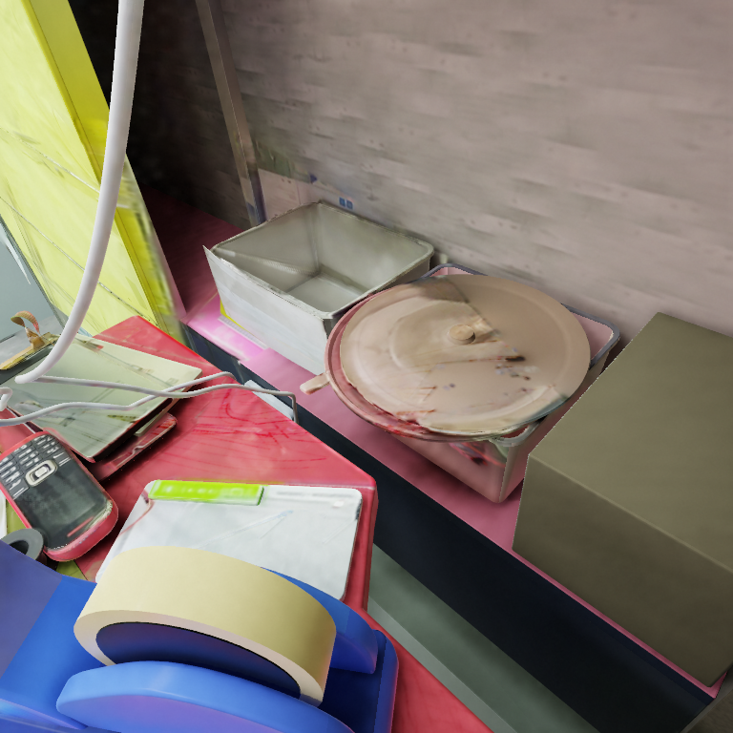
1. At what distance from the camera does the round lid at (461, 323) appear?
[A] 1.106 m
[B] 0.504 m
[B] 0.504 m
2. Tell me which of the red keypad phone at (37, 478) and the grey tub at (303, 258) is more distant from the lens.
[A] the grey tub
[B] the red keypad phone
[A] the grey tub
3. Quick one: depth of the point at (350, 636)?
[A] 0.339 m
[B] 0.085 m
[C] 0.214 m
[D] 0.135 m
[C] 0.214 m
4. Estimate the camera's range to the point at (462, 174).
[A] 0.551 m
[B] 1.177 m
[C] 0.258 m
[A] 0.551 m
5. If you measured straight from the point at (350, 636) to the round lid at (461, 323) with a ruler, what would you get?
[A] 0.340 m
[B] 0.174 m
[A] 0.340 m
